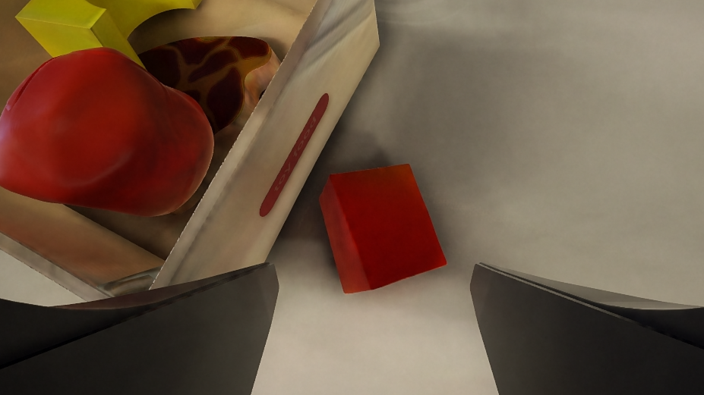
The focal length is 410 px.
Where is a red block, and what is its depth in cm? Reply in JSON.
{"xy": [376, 233], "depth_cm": 13.7}
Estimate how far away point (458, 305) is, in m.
0.17
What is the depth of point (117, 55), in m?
0.12
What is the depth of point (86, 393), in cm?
4.6
